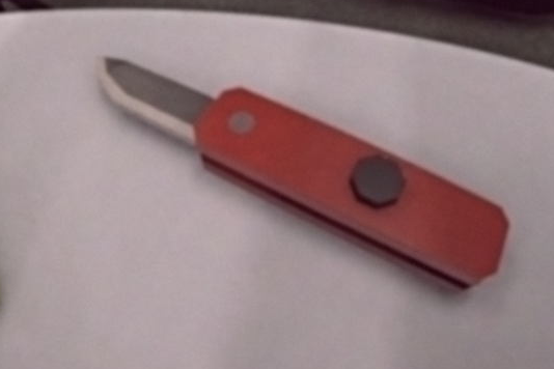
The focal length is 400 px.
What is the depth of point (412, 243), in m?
0.097
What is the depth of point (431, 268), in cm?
10.4
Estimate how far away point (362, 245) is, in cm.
11.0
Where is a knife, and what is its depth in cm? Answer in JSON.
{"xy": [384, 214], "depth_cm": 10.0}
